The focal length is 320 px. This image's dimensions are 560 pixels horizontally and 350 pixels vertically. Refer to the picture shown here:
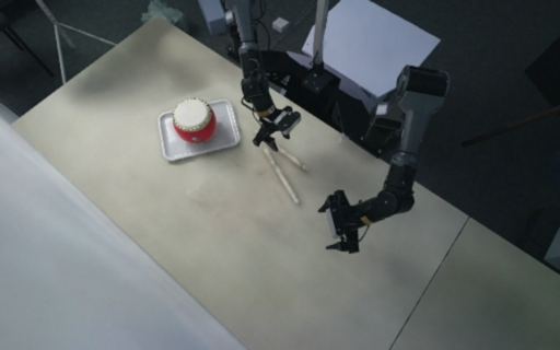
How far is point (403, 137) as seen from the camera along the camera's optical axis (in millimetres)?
697

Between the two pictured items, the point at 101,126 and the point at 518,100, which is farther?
the point at 518,100

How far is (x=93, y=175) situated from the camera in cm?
105.7

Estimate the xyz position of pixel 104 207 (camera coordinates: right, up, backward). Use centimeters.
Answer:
(-54.9, -10.1, -101.4)

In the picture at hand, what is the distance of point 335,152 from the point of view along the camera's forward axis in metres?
1.10

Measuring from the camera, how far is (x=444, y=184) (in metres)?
1.87

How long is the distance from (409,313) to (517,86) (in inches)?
78.87

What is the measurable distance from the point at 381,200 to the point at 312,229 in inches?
12.65

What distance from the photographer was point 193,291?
3.012ft

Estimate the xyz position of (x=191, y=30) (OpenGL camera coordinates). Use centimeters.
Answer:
(-63.2, 104.0, -232.9)

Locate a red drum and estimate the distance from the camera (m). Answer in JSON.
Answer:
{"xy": [199, 129], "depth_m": 1.017}

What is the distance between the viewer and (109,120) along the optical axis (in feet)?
3.74

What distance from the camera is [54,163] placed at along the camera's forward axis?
1072 millimetres

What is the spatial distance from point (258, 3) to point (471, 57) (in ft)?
5.18

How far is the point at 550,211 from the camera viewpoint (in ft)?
5.47

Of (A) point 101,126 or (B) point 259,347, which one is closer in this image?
(B) point 259,347

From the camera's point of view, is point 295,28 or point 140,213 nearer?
point 140,213

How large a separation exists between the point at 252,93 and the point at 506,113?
1.95 metres
